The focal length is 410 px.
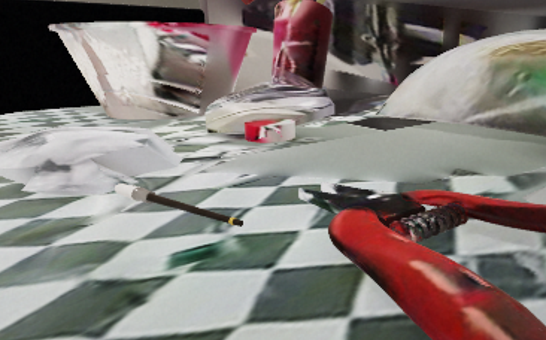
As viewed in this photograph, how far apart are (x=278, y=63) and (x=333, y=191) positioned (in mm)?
375

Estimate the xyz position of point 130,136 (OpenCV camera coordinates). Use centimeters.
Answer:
(-9.0, -2.3, 29.2)

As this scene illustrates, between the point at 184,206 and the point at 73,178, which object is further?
the point at 73,178

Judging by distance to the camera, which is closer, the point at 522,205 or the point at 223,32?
the point at 522,205

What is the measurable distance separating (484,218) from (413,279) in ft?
0.214

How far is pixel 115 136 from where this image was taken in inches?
11.29

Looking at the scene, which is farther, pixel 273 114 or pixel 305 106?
pixel 305 106

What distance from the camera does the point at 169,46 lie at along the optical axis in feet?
1.505

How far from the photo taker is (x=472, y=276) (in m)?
0.111

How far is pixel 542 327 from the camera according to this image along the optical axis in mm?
88

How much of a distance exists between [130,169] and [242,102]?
200 millimetres

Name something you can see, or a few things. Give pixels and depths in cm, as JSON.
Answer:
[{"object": "round tapered container", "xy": [133, 76], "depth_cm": 47.6}, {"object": "pink cup", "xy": [300, 23], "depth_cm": 53.8}, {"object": "small red white block", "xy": [285, 130], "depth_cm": 35.7}, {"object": "white crumpled tissue", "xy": [57, 149], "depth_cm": 26.6}]

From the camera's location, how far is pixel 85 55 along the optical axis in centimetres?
48.2

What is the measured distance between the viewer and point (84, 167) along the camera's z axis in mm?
256

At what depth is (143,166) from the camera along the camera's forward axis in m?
0.279

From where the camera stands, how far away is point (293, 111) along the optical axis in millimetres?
449

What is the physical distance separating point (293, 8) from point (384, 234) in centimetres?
46.7

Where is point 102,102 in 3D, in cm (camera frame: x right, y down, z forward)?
(-19.4, -8.2, 52.6)
